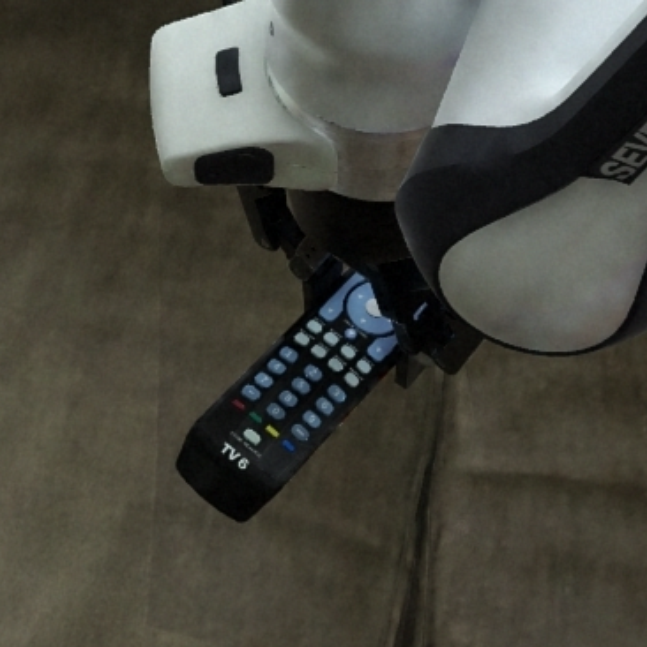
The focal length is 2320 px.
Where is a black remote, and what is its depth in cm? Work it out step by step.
Position in the image: (326, 356)
Opposite edges: (256, 360), (330, 434)
Span in pixels = sqrt((330 - 256)^2 + (434 - 360)^2) = 105 px
Real span ≈ 4.8 cm
Distance = focal length * real span / span in pixels = 2320 * 4.8 / 105 = 106.1 cm
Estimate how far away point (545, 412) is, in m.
1.237
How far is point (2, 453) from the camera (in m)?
1.208
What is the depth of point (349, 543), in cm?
120.1
